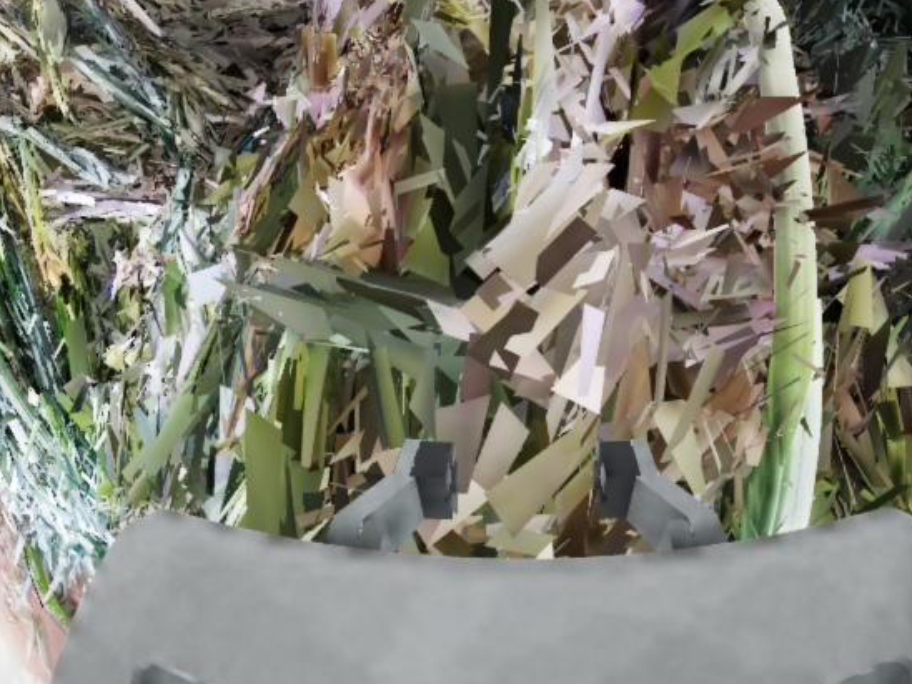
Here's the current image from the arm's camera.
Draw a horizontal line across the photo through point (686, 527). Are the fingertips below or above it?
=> Above.
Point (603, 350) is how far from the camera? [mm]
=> 176mm.
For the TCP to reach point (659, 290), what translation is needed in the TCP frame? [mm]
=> 62mm right, 19mm up and 86mm forward.
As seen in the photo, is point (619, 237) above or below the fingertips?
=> Above.
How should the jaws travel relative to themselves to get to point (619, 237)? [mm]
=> 39mm right, 46mm up and 75mm forward.
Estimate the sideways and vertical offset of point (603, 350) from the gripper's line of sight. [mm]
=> 31mm right and 6mm up.
